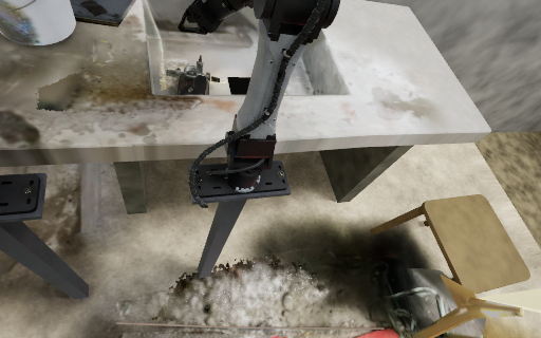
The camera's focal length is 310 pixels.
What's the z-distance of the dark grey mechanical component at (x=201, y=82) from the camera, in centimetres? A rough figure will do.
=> 91 cm
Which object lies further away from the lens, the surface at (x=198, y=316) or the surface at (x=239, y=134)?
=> the surface at (x=198, y=316)
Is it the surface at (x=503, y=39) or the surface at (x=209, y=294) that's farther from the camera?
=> the surface at (x=503, y=39)
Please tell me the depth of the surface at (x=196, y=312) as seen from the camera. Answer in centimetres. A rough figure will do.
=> 130 cm
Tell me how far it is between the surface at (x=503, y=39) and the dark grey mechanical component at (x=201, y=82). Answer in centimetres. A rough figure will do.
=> 165 cm
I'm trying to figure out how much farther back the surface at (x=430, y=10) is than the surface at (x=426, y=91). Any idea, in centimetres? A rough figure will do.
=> 32 cm
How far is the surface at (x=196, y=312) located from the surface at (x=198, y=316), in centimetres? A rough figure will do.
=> 2 cm
